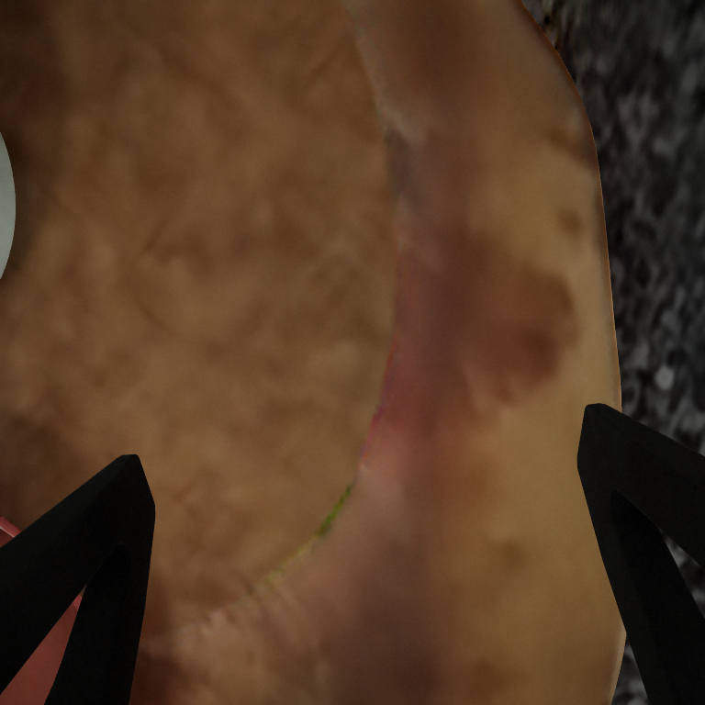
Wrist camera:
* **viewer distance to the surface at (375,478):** 0.234 m
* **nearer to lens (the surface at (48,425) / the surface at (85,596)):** The surface at (85,596)
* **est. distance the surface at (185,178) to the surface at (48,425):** 0.110 m
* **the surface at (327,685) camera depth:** 0.243 m
